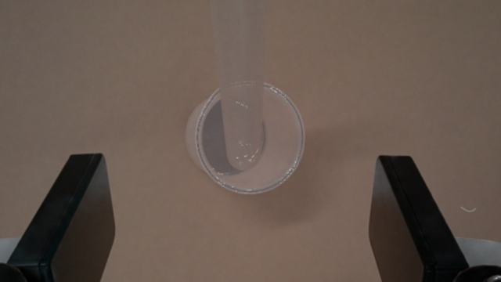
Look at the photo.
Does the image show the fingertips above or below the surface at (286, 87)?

The fingertips appear below the surface at (286, 87) in the image.

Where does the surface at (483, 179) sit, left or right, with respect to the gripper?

Right, I think.

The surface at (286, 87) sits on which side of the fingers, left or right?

right

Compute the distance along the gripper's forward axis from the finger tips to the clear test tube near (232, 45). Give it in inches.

About 2.8 in along the axis.

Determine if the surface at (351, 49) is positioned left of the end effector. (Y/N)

N

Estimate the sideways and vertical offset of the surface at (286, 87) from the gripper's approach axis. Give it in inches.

Go 0.9 in right and 2.1 in down.

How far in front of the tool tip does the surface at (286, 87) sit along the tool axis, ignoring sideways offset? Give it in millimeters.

Still 179 mm.

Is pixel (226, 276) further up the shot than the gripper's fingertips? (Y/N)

N.

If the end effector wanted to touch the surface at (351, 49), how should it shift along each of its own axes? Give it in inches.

You'd move 2.3 in right, 1.5 in down and 7.8 in forward.

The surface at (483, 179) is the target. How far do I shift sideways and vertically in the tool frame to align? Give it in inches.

To line the gripper up with the surface at (483, 179) in its own frame, it should move 5.7 in right and 4.5 in down.

